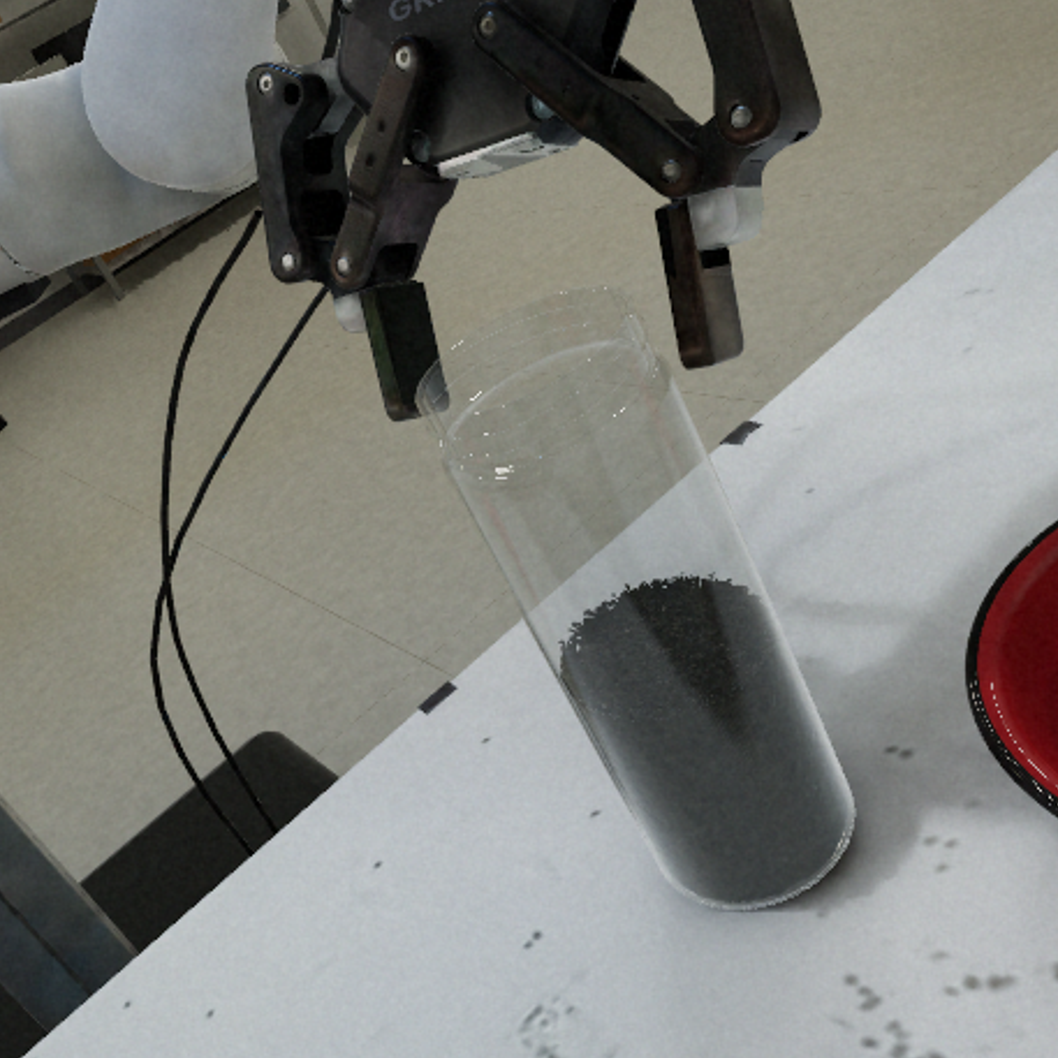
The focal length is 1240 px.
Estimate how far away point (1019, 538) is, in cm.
44.9
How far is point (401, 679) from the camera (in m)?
1.590
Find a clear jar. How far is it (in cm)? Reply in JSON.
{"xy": [677, 628], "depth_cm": 31.8}
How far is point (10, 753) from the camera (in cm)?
192.9
